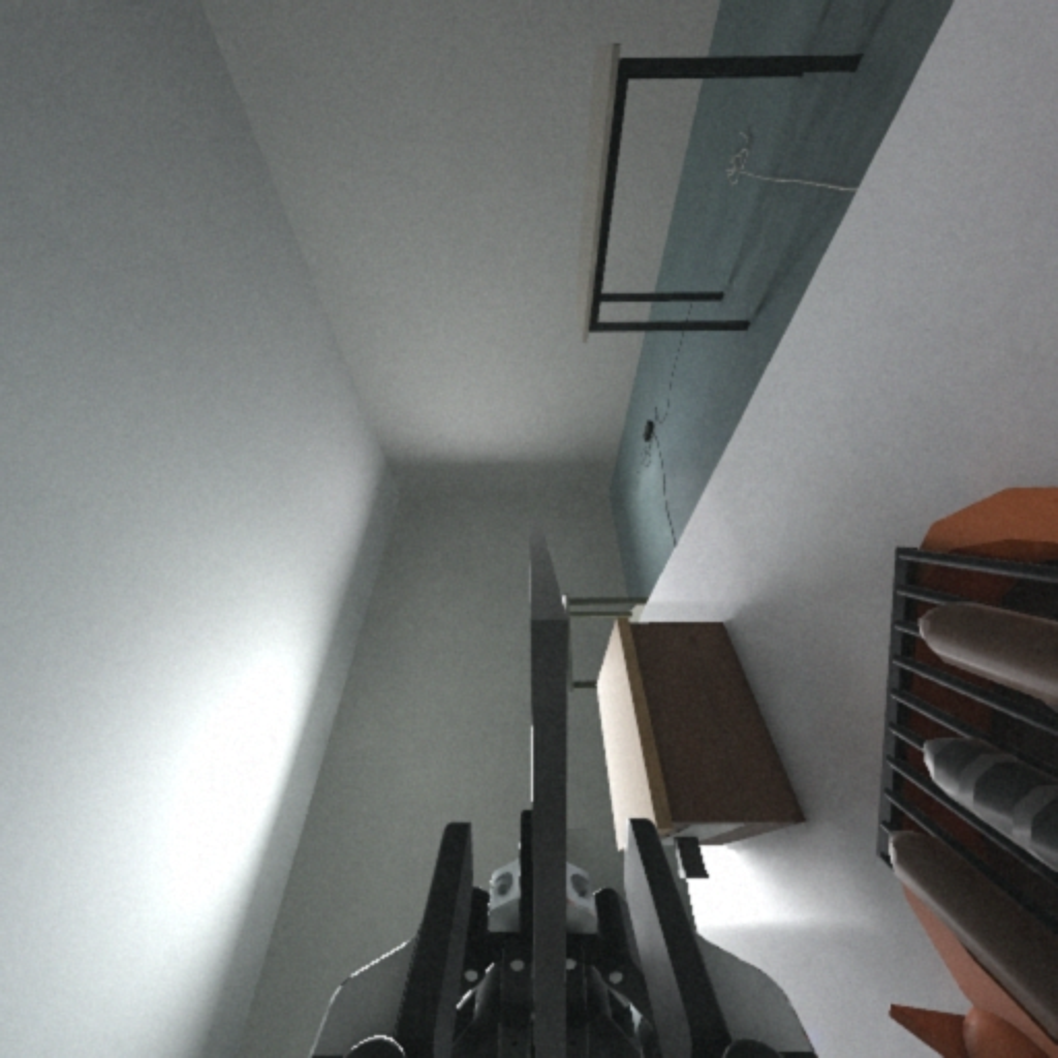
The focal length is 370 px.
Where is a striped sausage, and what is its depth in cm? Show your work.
Location: (1030, 804)
Edges: (981, 819), (1022, 761)
Size in pixels = √((1022 - 981)² + (819 - 761)²) = 71 px
Physical size ≈ 2.3 cm
Depth = focal length · physical size / size in pixels = 370 · 2.3 / 71 = 12.0 cm
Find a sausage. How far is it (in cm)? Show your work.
Location: (1015, 664)
Edges: (983, 675), (1008, 609)
Size in pixels = √((1008 - 983)² + (675 - 609)²) = 71 px
Physical size ≈ 2.3 cm
Depth = focal length · physical size / size in pixels = 370 · 2.3 / 71 = 12.0 cm
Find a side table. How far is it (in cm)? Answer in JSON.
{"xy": [598, 218], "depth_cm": 132.9}
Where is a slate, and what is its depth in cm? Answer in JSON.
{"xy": [546, 713], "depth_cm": 6.8}
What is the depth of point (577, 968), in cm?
14.3
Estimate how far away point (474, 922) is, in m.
0.16
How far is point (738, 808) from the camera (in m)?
0.32
